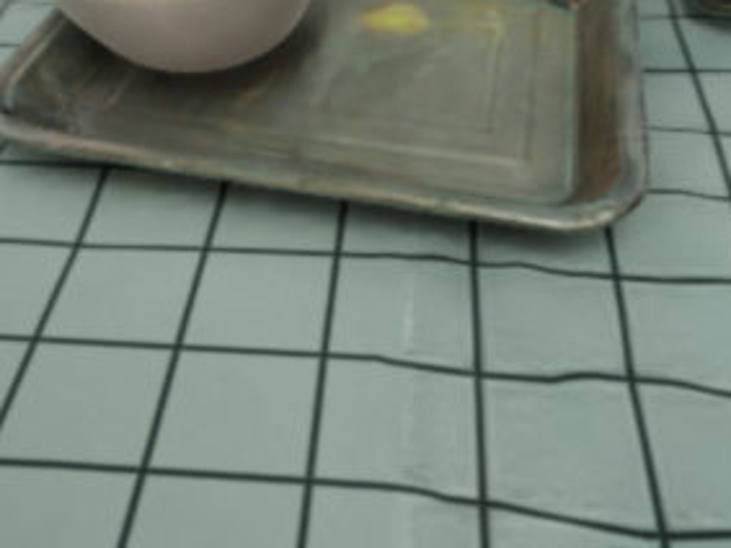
Distance (the point at 719,99, the point at 288,125) (cm):
18
the point at 512,3 distance to camera (cm):
25
nearer of the point at 515,541 and the point at 288,125:
point at 515,541
the point at 399,404 distance from lens (cm):
16
